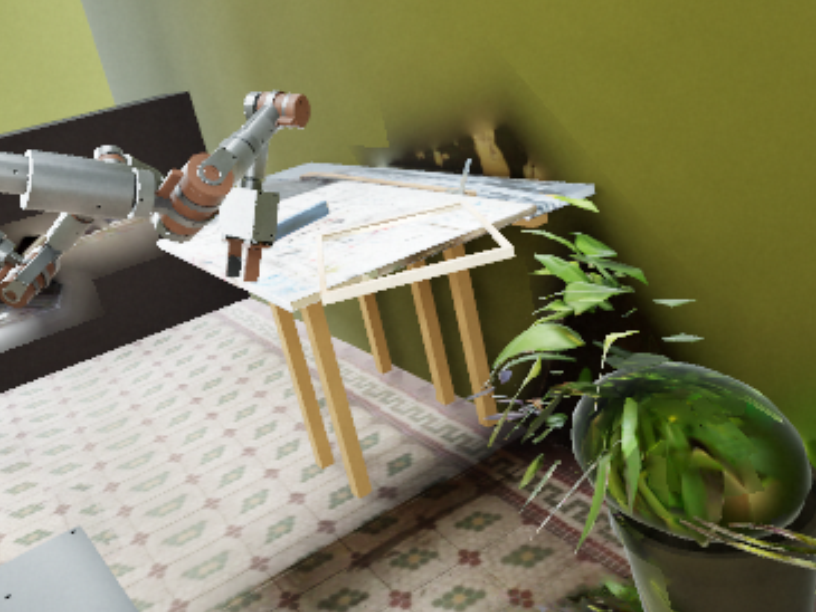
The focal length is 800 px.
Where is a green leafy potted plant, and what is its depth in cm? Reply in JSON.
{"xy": [703, 465], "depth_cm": 117.1}
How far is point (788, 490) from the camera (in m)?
1.17
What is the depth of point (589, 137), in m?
1.80
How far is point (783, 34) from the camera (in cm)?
134.0
